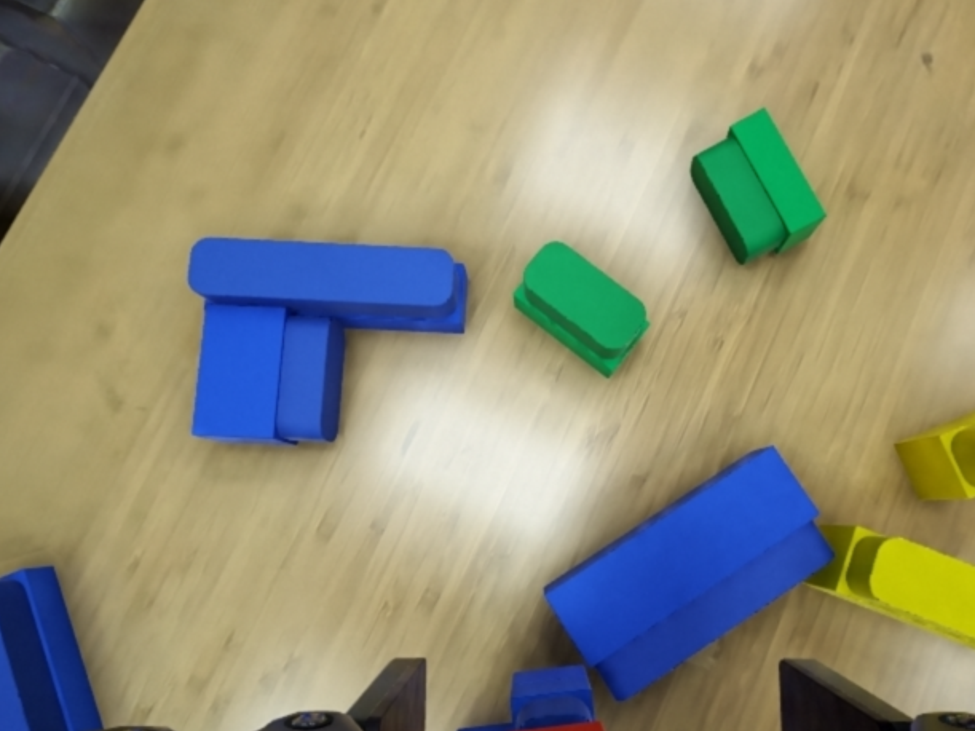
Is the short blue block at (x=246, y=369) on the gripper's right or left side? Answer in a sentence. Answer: To center on the short blue block at (x=246, y=369), the arm must translate left.
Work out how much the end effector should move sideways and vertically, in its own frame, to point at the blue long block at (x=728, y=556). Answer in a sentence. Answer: To line the gripper up with the blue long block at (x=728, y=556) in its own frame, it should move 7.4 centimetres to the right and 2.0 centimetres up.
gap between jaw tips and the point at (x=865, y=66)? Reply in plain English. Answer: Straight-line range from the fingertips to the point at (x=865, y=66): 38.6 centimetres.
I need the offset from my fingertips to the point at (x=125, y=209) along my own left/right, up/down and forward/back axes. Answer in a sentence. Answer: My fingers reach the point at (x=125, y=209) once I move 23.4 centimetres to the left, 20.1 centimetres up and 19.1 centimetres forward.
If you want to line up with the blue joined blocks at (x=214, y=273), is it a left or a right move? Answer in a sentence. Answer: The lateral correction needed for the blue joined blocks at (x=214, y=273) is to the left.
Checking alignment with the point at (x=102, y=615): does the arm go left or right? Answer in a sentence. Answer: In the photo, the point at (x=102, y=615) is found to the left of the gripper.
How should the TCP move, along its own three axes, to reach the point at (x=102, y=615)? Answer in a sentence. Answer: The fingertips will meet the point at (x=102, y=615) after a gripper-frame move of 22.8 centimetres to the left, 1.0 centimetres down and 19.2 centimetres forward.
